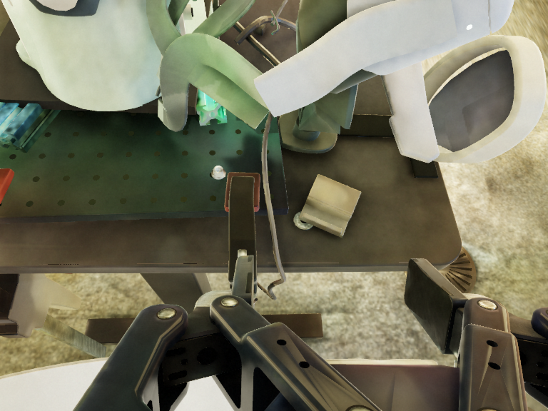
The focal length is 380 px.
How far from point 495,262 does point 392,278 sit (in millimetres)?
335

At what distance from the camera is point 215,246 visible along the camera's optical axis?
1.086 ft

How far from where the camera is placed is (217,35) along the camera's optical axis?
0.843ft

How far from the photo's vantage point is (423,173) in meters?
0.376

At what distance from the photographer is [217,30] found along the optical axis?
10.15 inches

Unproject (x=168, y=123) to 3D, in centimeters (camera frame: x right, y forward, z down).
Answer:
(-8.6, 30.3, -6.6)

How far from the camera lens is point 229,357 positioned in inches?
4.45

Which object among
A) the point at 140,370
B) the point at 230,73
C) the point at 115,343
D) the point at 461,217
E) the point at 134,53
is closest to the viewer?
the point at 140,370

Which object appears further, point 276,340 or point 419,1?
point 419,1

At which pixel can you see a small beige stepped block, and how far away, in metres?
[326, 199], 0.340 metres

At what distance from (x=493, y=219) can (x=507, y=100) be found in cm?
107.4

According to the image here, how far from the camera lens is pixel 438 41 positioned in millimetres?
202

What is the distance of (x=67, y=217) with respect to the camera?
32.6 cm

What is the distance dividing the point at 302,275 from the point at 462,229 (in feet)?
1.800

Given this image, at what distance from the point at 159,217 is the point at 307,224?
0.439ft

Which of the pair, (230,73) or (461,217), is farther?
(461,217)

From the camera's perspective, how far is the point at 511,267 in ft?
3.785

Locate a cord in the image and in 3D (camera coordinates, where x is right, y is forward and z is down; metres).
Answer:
(273, 297), at (0.000, 0.417, 0.102)

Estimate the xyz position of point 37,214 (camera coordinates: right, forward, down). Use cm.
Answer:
(-20.4, 32.3, 0.8)
